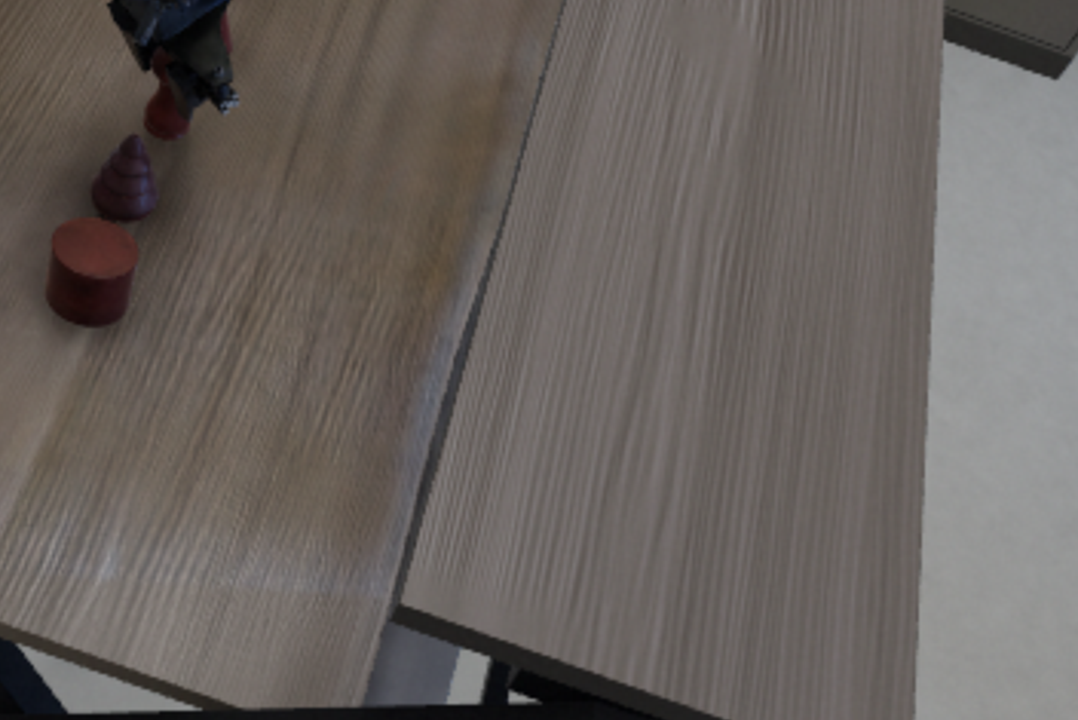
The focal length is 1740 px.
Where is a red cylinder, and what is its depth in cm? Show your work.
Position in the image: (93, 258)
Edges: (83, 327), (99, 217)
Span in pixels = sqrt((99 - 83)^2 + (327 - 217)^2) = 111 px
Physical span ≈ 5.4 cm
Distance = focal length * physical span / span in pixels = 1740 * 5.4 / 111 = 84.6 cm
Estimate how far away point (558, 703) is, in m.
0.654
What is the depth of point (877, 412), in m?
0.748
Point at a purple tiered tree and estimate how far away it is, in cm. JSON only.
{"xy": [111, 188], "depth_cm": 86.6}
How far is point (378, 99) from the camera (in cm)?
98.0
